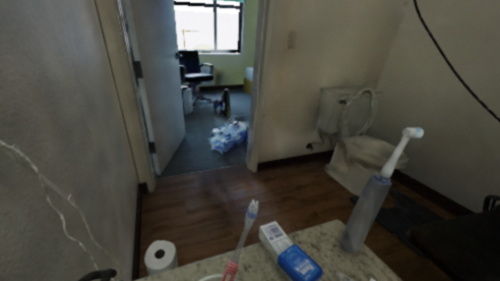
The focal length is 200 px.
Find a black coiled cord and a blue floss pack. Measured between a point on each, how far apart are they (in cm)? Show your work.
Black coiled cord: at (105, 278), depth ≈ 28.5 cm
Blue floss pack: at (310, 272), depth ≈ 27.2 cm
Difference in the image plane ≈ 28.4 cm
Depth difference = 28.5 - 27.2 = 1.3 cm
Distance = sqrt(difference in the image plane^2 + depth difference^2) = sqrt(28.4^2 + 1.3^2) = 28.4 cm
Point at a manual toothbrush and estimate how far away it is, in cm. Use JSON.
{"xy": [226, 280], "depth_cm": 21.9}
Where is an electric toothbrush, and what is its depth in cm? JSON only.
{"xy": [361, 218], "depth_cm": 31.0}
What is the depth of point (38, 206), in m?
0.393
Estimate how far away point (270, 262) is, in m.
0.332
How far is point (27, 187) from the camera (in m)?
0.373
